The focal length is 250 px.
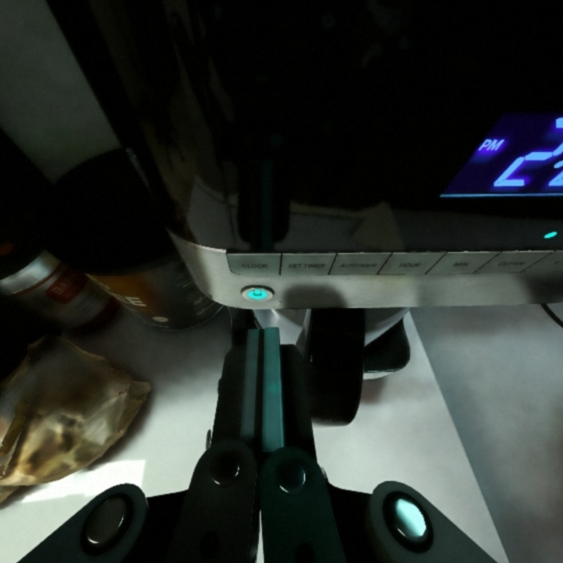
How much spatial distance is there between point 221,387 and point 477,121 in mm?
79

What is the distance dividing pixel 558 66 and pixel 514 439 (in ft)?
1.87

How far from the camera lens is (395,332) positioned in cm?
30.0

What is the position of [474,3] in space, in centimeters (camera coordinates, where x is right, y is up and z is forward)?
(2.3, 3.3, 2.9)

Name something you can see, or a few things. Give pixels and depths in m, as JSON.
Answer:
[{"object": "crumpled brown bag", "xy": [74, 391], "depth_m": 0.241}]

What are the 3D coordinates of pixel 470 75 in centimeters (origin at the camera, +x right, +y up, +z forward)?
(2.7, 3.0, 3.6)

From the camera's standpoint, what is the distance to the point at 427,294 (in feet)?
0.34

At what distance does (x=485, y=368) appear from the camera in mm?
471

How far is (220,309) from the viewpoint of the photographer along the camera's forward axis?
0.35 metres

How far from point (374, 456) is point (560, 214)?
30.0 centimetres

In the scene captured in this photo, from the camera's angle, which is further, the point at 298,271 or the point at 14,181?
the point at 14,181

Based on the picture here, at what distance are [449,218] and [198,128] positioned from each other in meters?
0.06

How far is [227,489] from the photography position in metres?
0.04

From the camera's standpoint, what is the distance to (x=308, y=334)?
0.14m

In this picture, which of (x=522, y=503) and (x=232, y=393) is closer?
(x=232, y=393)

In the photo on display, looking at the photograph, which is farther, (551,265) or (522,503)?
(522,503)

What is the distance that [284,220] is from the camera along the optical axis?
6.0 centimetres

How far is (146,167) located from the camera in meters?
0.05
